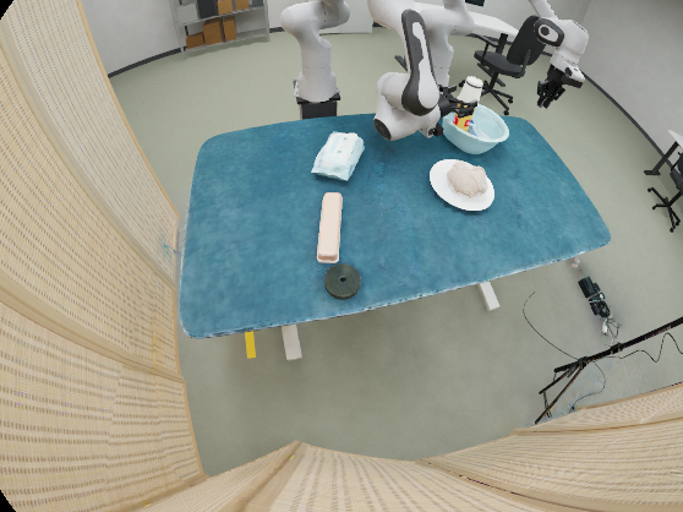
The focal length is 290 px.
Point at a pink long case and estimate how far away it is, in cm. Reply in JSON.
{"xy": [331, 224], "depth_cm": 70.3}
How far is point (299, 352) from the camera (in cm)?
125.0
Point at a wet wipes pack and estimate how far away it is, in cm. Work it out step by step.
Pixel: (339, 159)
Opposite edges: (323, 147), (356, 164)
Size in pixels = √((356 − 323)² + (164 − 147)²) = 37 px
Physical size ≈ 10.4 cm
Depth = focal length × physical size ÷ size in pixels = 290 × 10.4 ÷ 37 = 81.5 cm
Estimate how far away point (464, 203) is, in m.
0.79
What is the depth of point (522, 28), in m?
1.63
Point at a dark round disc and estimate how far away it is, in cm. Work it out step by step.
Pixel: (340, 288)
Opposite edges: (342, 263), (342, 300)
Size in pixels = 300 − 263 = 37 px
Physical size ≈ 8.5 cm
Depth = focal length × physical size ÷ size in pixels = 290 × 8.5 ÷ 37 = 66.6 cm
